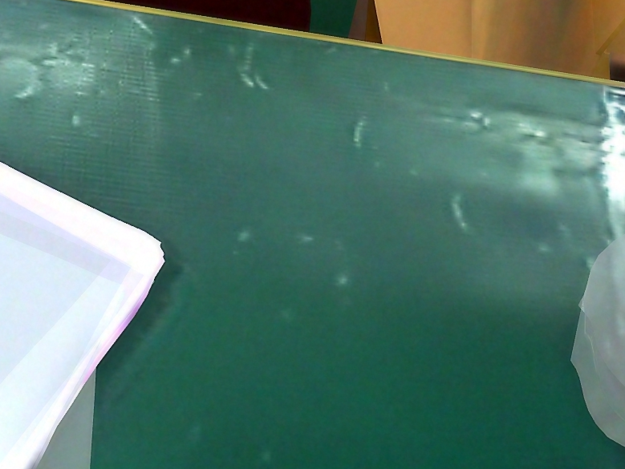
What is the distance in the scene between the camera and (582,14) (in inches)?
31.17

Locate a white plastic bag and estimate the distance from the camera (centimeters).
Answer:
(123, 249), 58.6 centimeters

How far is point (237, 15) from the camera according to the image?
1192 millimetres

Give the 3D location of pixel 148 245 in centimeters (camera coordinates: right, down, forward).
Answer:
(-6.5, 0.4, 59.9)

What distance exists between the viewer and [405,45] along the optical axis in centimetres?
110.0

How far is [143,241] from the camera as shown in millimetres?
600

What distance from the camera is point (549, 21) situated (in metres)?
0.864

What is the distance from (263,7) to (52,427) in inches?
27.71

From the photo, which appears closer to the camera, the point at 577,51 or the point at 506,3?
the point at 577,51

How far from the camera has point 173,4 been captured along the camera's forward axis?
1.189 meters

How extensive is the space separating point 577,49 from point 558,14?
5.8 cm

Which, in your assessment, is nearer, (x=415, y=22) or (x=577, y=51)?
(x=577, y=51)

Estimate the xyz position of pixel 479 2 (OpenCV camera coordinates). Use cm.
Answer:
(12.1, -16.9, 109.8)

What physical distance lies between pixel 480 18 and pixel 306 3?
0.181 m

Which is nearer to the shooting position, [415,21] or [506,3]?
[506,3]

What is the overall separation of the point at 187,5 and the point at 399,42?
0.190 m

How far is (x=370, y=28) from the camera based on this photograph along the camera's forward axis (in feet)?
3.669

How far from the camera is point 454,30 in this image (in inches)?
43.87
